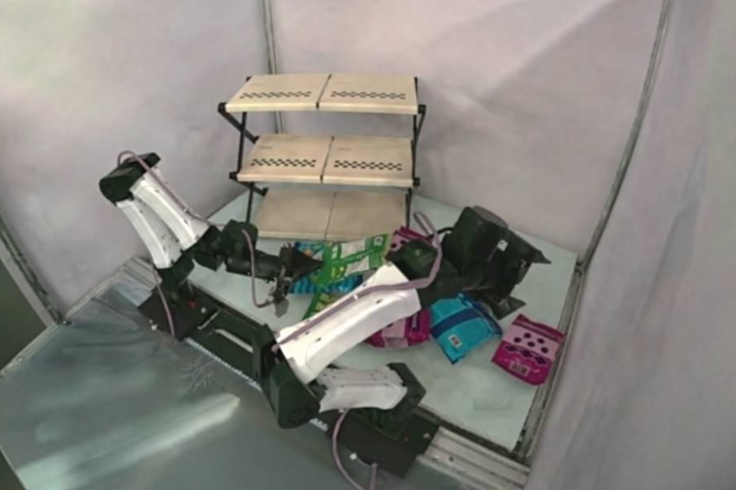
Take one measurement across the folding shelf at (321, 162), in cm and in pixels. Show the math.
True size: about 47.7 cm
Endpoints: (321, 73), (321, 239)
Size in the image = 239 - 73 = 166 px
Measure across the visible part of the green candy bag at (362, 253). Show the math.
True size: about 16.4 cm
Endpoints: (320, 268), (390, 244)
Size in the image = sqrt((390 - 320)^2 + (268 - 244)^2) = 74 px
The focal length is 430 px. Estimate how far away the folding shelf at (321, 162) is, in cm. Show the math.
Distance = focal length * true size / size in the image = 430 * 47.7 / 166 = 123.6 cm
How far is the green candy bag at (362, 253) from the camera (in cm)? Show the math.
Distance = focal length * true size / size in the image = 430 * 16.4 / 74 = 95.3 cm
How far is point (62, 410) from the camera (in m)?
0.86
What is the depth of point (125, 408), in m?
0.87
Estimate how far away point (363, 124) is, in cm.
139.9
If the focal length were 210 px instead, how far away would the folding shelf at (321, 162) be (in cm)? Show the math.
Distance = focal length * true size / size in the image = 210 * 47.7 / 166 = 60.3 cm
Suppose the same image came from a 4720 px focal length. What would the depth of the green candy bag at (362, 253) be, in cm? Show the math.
Distance = focal length * true size / size in the image = 4720 * 16.4 / 74 = 1046.1 cm
